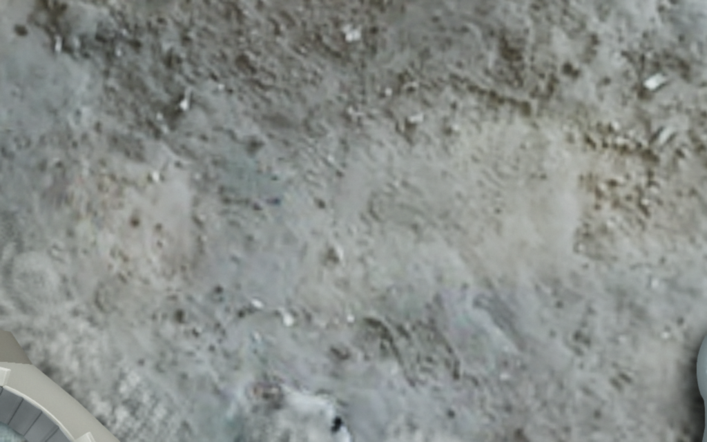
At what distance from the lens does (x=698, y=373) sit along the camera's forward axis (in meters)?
0.232

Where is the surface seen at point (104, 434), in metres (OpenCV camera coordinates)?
(-0.093, 0.080, 0.233)

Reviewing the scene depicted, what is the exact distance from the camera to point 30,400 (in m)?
0.195

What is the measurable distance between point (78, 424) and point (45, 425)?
0.106ft

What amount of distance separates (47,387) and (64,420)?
21mm

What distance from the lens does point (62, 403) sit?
22.9 centimetres

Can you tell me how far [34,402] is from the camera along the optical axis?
0.195 metres

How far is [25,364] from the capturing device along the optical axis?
0.782 feet

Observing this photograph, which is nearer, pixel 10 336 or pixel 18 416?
pixel 18 416

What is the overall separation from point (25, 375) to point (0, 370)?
0.116 feet

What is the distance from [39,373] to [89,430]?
3.3 centimetres

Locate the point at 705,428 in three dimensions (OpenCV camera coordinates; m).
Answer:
(0.129, 0.076, 0.229)

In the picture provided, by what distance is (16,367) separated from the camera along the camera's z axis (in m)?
0.230

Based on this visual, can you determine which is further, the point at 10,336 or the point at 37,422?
the point at 10,336

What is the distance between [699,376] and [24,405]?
9.20 inches

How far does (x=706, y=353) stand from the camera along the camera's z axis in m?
0.229

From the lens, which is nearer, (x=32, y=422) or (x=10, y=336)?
(x=32, y=422)

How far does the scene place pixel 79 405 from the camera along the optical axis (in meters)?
0.238

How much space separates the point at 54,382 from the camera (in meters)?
0.242

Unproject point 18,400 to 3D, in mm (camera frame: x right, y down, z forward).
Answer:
(-105, 56, 195)
